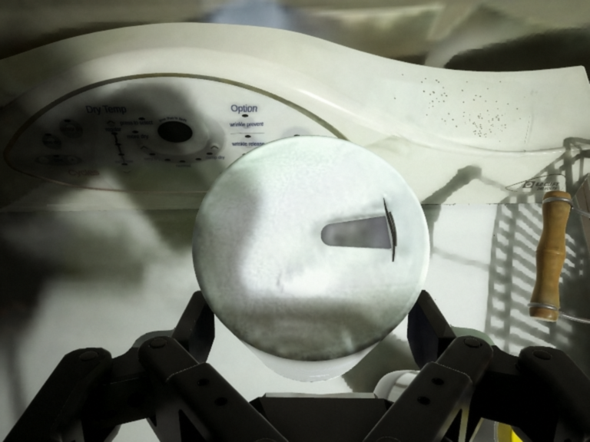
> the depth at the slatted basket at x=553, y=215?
~0.370m.
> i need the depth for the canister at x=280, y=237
~0.162m.
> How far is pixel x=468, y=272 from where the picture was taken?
~0.495m.
